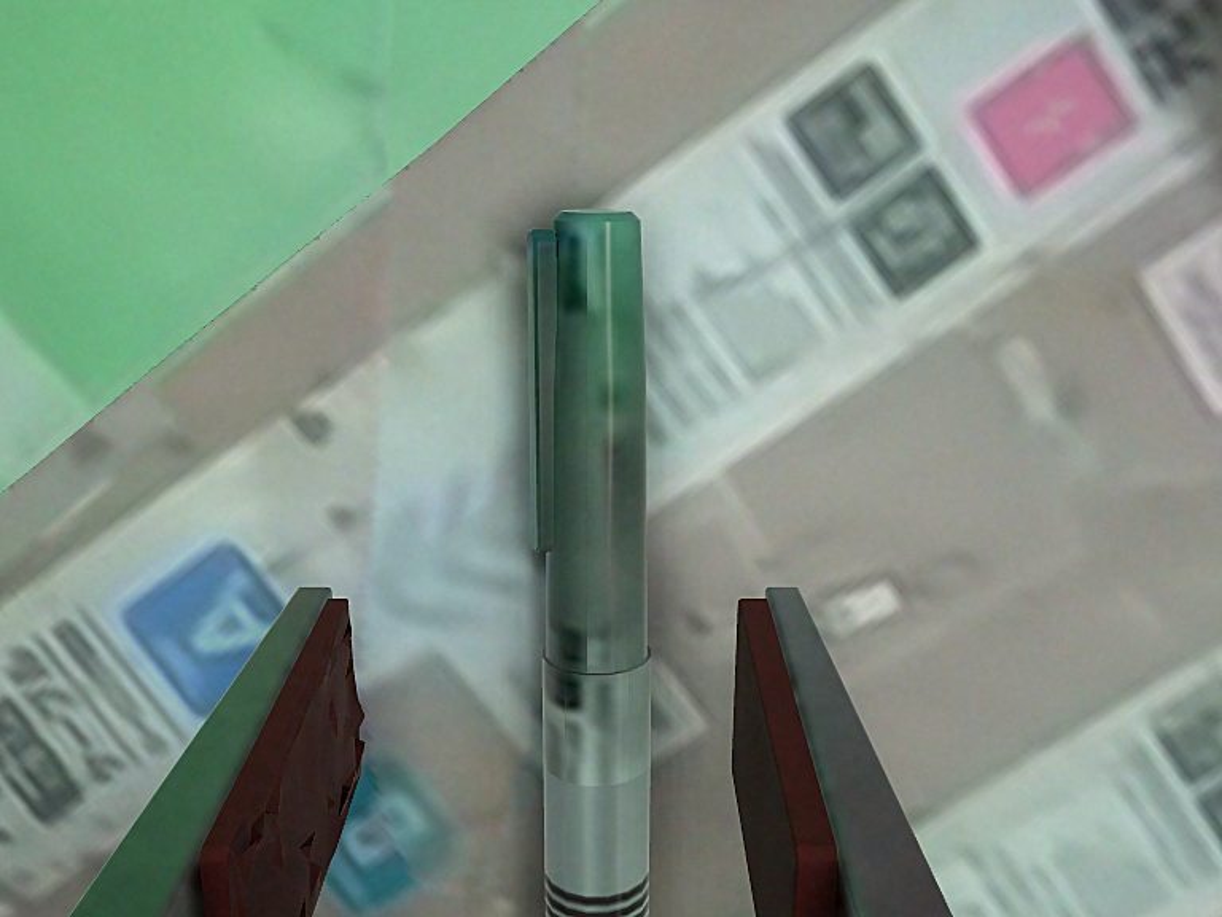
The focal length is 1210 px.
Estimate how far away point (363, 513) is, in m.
0.162
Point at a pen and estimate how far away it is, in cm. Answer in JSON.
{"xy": [599, 815], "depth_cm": 15.6}
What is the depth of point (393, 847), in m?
0.172
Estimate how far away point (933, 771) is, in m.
0.170
